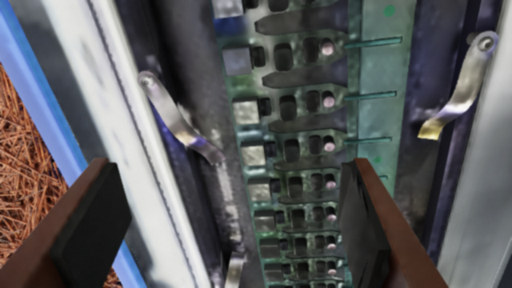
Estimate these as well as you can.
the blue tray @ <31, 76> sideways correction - 0.09 m left
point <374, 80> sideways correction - 0.07 m right
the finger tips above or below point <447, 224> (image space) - above
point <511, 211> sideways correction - 0.17 m right
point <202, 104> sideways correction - 0.02 m left
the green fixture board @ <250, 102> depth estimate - 0.18 m
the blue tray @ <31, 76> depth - 0.14 m
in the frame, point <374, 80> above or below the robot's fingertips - above
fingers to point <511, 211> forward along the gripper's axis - 0.07 m
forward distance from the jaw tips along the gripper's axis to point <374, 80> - 0.08 m
